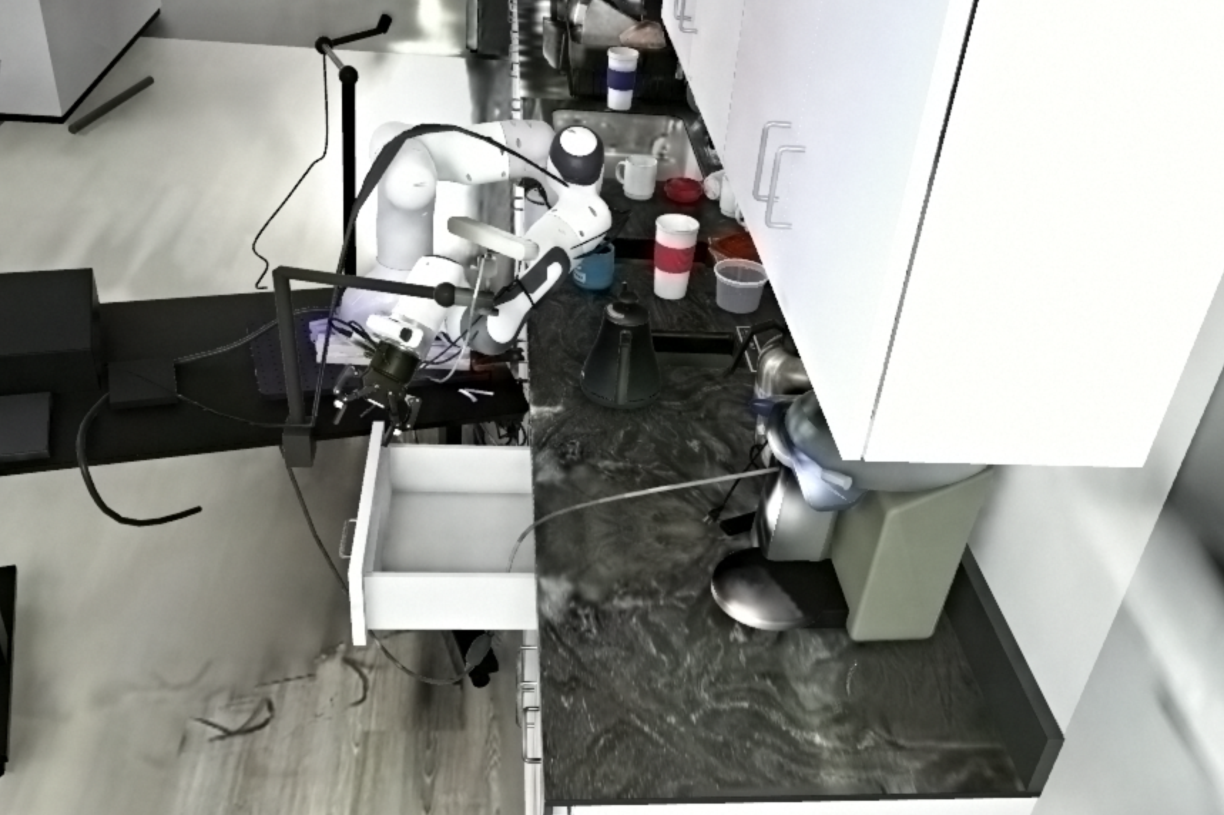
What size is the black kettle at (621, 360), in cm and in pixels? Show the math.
Real size: about 15.3 cm
Edge pixels: (619, 408), (624, 324)
Apparent size = sqrt((624 - 619)^2 + (408 - 324)^2) = 84 px
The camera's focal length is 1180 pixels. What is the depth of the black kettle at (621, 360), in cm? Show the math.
Distance from the camera = focal length * real size / apparent size = 1180 * 15.3 / 84 = 214.9 cm
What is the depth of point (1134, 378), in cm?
119.7
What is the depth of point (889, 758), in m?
1.500
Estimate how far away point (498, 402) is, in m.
2.330
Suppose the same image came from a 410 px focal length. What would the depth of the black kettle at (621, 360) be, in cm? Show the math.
Distance from the camera = focal length * real size / apparent size = 410 * 15.3 / 84 = 74.7 cm
